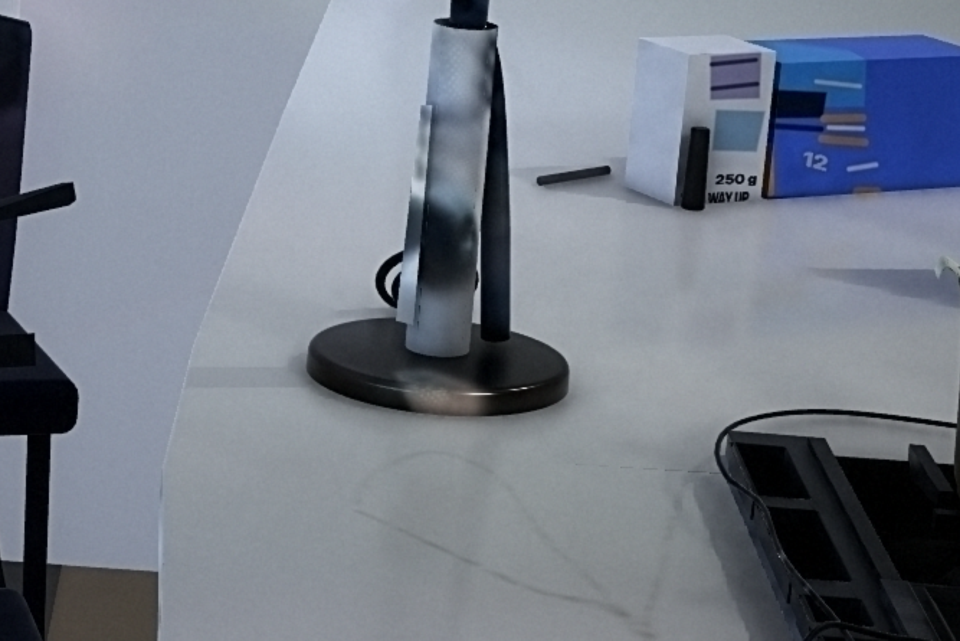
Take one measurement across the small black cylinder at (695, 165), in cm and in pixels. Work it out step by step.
Physical size ≈ 6.9 cm
Opposite edges: (692, 210), (698, 127)
Size in pixels = sqrt((698 - 692)^2 + (210 - 127)^2) = 83 px
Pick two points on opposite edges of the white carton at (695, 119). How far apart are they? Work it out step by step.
Physical size ≈ 11.3 cm
Opposite edges: (631, 113), (768, 127)
Size in pixels = sqrt((768 - 631)^2 + (127 - 113)^2) = 138 px
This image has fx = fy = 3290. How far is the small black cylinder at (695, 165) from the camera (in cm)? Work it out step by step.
Distance from the camera = focal length * physical size / size in pixels = 3290 * 6.9 / 83 = 273.5 cm
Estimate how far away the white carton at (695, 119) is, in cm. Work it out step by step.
Distance from the camera = focal length * physical size / size in pixels = 3290 * 11.3 / 138 = 269.4 cm
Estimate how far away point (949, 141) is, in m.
2.837
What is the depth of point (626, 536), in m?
1.863
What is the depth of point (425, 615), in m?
1.712
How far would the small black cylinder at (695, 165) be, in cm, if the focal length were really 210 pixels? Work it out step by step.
Distance from the camera = focal length * physical size / size in pixels = 210 * 6.9 / 83 = 17.5 cm
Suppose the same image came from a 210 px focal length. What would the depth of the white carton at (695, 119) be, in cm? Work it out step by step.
Distance from the camera = focal length * physical size / size in pixels = 210 * 11.3 / 138 = 17.2 cm
